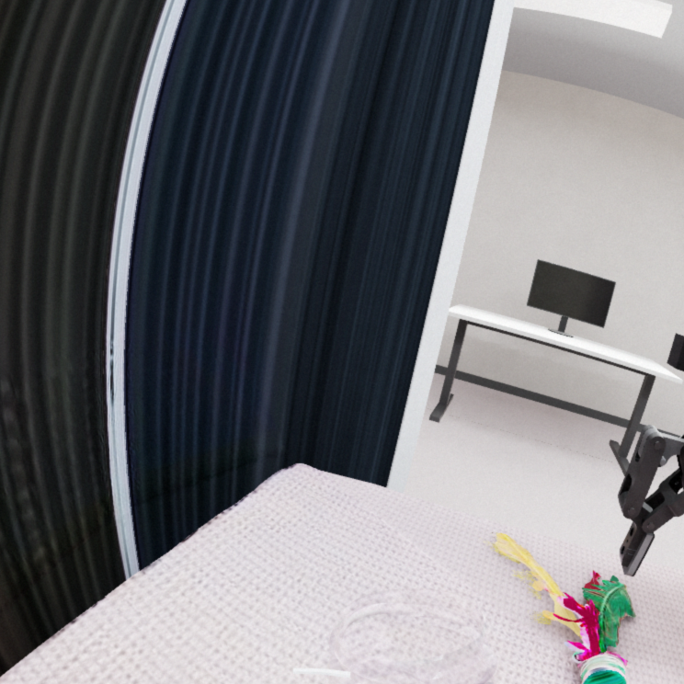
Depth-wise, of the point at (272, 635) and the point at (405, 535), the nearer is the point at (272, 635).
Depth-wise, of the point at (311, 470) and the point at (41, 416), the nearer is the point at (41, 416).
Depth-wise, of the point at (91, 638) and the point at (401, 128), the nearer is the point at (91, 638).
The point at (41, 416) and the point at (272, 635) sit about 11.7 inches from each other.
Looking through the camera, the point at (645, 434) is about 9.3 inches away.
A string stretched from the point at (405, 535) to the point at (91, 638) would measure 13.9 inches.
